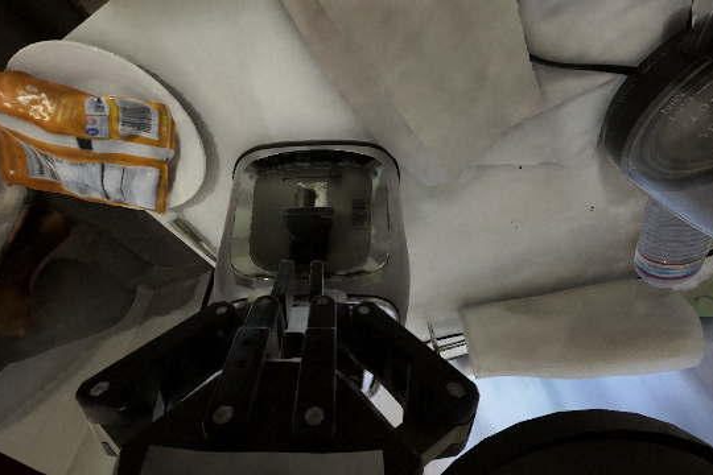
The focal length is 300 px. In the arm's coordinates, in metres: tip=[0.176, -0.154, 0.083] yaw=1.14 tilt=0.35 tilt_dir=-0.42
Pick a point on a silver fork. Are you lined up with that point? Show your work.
Silver fork: at (176, 224)
Spot straight below the gripper: (306, 224)
Error right in the image ≈ -0.179 m
Error up in the image ≈ -0.118 m
Image right, in the arm's axes = (cos(yaw), sin(yaw)) = (cos(1.14), sin(1.14)) = (0.418, 0.909)
Image up, in the arm's axes = (-sin(yaw), cos(yaw)) = (-0.909, 0.418)
Move = error right * image right + error up * image up = -0.179 * (0.418, 0.909) + (-0.118) * (-0.909, 0.418) = (0.032, -0.212) m
New position = tip + move = (0.176, -0.154) + (0.032, -0.212) = (0.208, -0.366) m
Length of the move = sqrt(0.032^2 + (-0.212)^2) = 0.214 m
Lined up (within 0.02 m)? 0.214 >= 0.02, so no
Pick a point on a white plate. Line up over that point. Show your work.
White plate: at (185, 181)
Spot straight below the gripper: (306, 224)
Error right in the image ≈ -0.143 m
Error up in the image ≈ -0.049 m, after correcting for the viewing angle (in raw pixels, the point is above the landing spot)
Image right, in the arm's axes = (cos(yaw), sin(yaw)) = (cos(1.14), sin(1.14)) = (0.418, 0.909)
Image up, in the arm's axes = (-sin(yaw), cos(yaw)) = (-0.909, 0.418)
Move = error right * image right + error up * image up = -0.143 * (0.418, 0.909) + (-0.049) * (-0.909, 0.418) = (-0.015, -0.150) m
New position = tip + move = (0.176, -0.154) + (-0.015, -0.150) = (0.161, -0.304) m
Length of the move = sqrt((-0.015)^2 + (-0.150)^2) = 0.151 m
Lined up to begin with (within 0.02 m)? 0.151 >= 0.02, so no
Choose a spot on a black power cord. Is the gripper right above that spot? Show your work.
Black power cord: at (621, 69)
Spot straight below the gripper: (306, 224)
Error right in the image ≈ 0.269 m
Error up in the image ≈ 0.061 m
Image right, in the arm's axes = (cos(yaw), sin(yaw)) = (cos(1.14), sin(1.14)) = (0.418, 0.909)
Image up, in the arm's axes = (-sin(yaw), cos(yaw)) = (-0.909, 0.418)
Move = error right * image right + error up * image up = 0.269 * (0.418, 0.909) + 0.061 * (-0.909, 0.418) = (0.057, 0.270) m
New position = tip + move = (0.176, -0.154) + (0.057, 0.270) = (0.233, 0.116) m
Length of the move = sqrt(0.057^2 + 0.270^2) = 0.276 m
Lined up (within 0.02 m)? 0.276 >= 0.02, so no
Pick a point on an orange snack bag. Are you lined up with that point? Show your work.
Orange snack bag: at (126, 143)
Spot straight below the gripper: (306, 224)
Error right in the image ≈ -0.180 m
Error up in the image ≈ 0.001 m
Image right, in the arm's axes = (cos(yaw), sin(yaw)) = (cos(1.14), sin(1.14)) = (0.418, 0.909)
Image up, in the arm's axes = (-sin(yaw), cos(yaw)) = (-0.909, 0.418)
Move = error right * image right + error up * image up = -0.180 * (0.418, 0.909) + 0.001 * (-0.909, 0.418) = (-0.076, -0.163) m
New position = tip + move = (0.176, -0.154) + (-0.076, -0.163) = (0.100, -0.317) m
Length of the move = sqrt((-0.076)^2 + (-0.163)^2) = 0.180 m
Lined up (within 0.02 m)? 0.180 >= 0.02, so no
